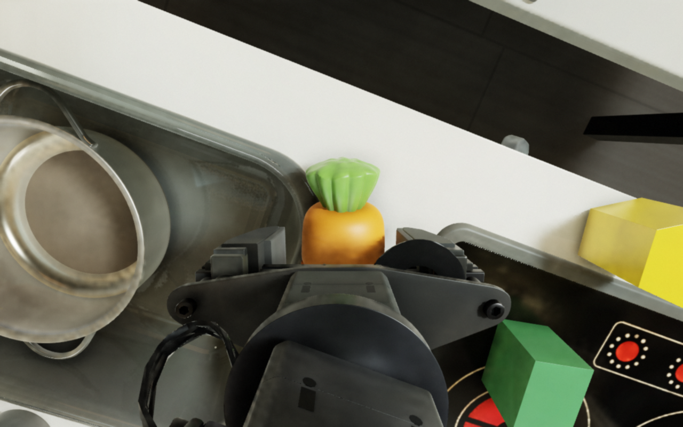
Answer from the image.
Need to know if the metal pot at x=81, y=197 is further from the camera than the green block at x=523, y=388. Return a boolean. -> true
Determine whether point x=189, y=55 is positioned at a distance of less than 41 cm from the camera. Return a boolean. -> true
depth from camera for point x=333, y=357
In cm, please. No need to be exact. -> Estimated at 6 cm.
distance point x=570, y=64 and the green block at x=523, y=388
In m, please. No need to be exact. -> Approximately 0.73 m.
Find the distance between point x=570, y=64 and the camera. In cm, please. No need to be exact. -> Approximately 69 cm.
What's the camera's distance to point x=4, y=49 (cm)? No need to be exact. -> Maybe 16 cm.
